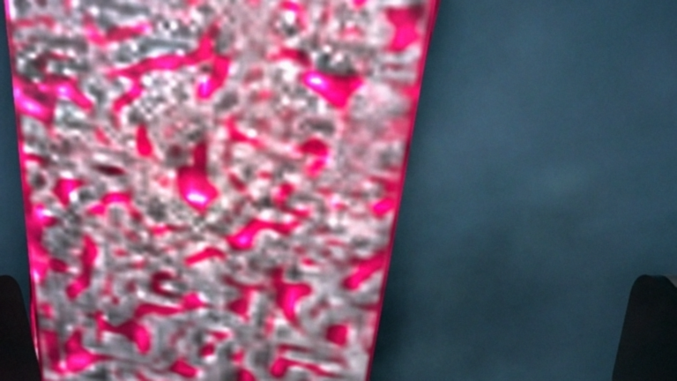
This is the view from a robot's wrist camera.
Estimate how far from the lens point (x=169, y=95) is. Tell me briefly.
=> Close to 0.092 metres.
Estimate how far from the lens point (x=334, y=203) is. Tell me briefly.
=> Close to 0.099 metres.
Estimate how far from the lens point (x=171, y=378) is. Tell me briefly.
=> Close to 0.113 metres.
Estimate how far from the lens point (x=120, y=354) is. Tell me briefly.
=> Close to 0.111 metres.
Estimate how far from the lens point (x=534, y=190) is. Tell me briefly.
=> Close to 0.108 metres.
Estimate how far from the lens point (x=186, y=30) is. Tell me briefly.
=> Close to 0.088 metres.
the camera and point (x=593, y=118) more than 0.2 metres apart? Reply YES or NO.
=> NO
